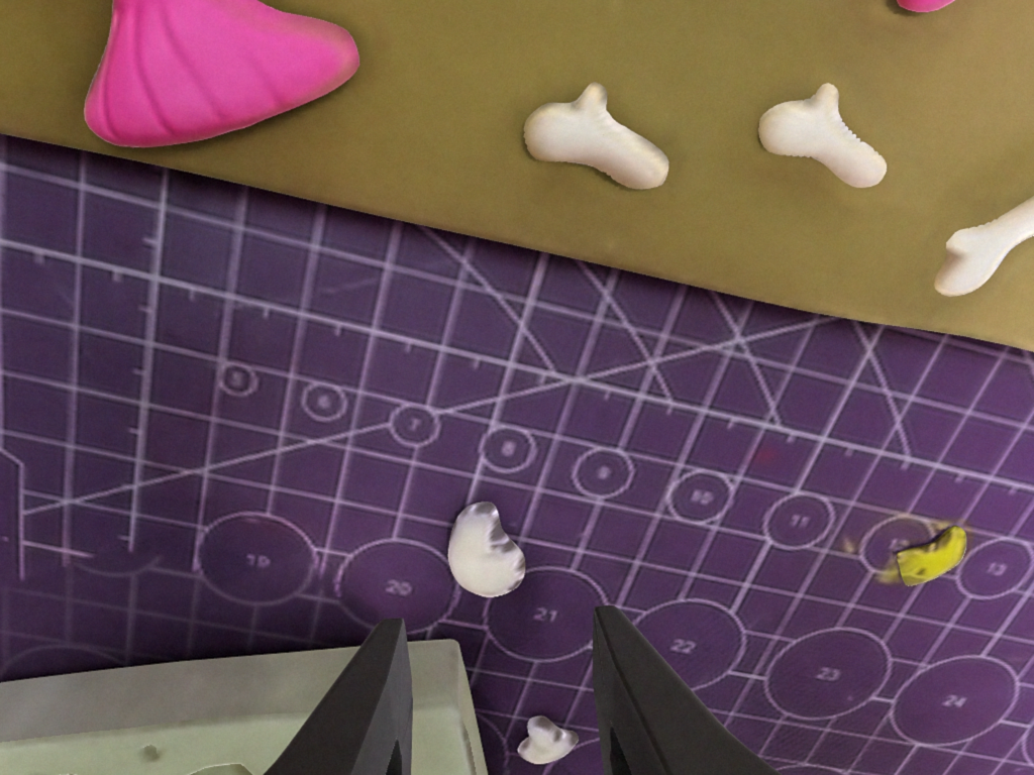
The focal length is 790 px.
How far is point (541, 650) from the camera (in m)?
0.142
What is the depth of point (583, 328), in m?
0.114
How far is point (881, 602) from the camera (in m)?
0.141
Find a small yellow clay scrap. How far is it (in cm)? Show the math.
Location: (942, 558)
Endpoints: (900, 572), (966, 541)
Apparent size = sqrt((966 - 900)**2 + (572 - 541)**2) = 73 px
Actual size ~ 1.2 cm
Depth = focal length * actual size / apparent size = 790 * 1.2 / 73 = 13.0 cm
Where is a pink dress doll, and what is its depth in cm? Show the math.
Location: (186, 61)
Endpoints: (96, 73), (354, 73)
Apparent size = 354 - 96 = 258 px
Actual size ~ 2.7 cm
Depth = focal length * actual size / apparent size = 790 * 2.7 / 258 = 8.3 cm
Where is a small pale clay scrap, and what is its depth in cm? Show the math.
Location: (474, 535)
Endpoints: (451, 571), (508, 537)
Apparent size = sqrt((508 - 451)**2 + (571 - 537)**2) = 66 px
Actual size ~ 1.1 cm
Depth = focal length * actual size / apparent size = 790 * 1.1 / 66 = 13.2 cm
